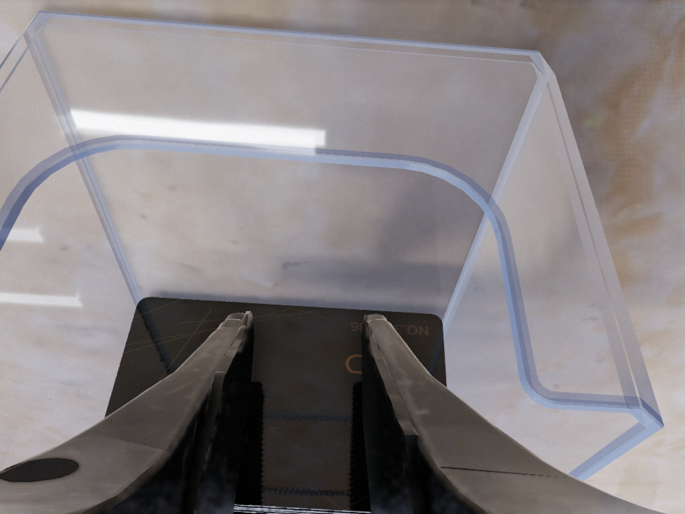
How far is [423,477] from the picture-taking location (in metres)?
0.078

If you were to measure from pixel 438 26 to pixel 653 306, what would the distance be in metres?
0.110

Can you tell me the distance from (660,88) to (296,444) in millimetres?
109

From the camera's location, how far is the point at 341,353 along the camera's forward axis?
161mm

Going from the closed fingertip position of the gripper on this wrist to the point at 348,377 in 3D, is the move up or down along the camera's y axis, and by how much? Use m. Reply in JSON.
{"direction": "down", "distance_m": 0.021}

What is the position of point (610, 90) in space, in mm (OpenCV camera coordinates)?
(49, -30, 109)

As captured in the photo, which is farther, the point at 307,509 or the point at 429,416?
the point at 307,509

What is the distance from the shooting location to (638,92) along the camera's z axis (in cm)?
10.9

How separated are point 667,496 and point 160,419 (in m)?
0.316

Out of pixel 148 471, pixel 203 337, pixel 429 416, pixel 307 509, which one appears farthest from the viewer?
pixel 203 337

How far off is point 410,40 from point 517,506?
0.076 metres

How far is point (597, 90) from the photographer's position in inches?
4.30

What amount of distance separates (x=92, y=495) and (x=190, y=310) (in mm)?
112

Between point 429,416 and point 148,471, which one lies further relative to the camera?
point 429,416

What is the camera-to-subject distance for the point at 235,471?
0.406 ft

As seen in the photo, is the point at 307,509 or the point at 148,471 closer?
the point at 148,471

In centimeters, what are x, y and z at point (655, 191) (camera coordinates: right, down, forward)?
(6.8, -1.4, 13.0)

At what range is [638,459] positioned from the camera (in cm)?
26.8

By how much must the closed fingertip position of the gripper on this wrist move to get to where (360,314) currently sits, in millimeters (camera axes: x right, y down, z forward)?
(13, 6, 31)

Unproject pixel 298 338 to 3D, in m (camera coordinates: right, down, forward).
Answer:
(-0.012, 0.022, 0.163)

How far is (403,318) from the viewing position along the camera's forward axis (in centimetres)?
16.8

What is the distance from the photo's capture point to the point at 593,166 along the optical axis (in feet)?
0.409

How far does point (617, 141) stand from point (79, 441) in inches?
4.26

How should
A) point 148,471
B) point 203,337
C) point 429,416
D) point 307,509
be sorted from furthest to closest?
point 203,337 → point 307,509 → point 429,416 → point 148,471

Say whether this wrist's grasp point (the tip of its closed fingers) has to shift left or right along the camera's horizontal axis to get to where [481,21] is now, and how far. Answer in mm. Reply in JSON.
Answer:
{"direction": "right", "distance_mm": 31}

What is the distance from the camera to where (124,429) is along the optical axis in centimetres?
8.1

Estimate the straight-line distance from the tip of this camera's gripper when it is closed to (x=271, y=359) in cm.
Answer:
2.9
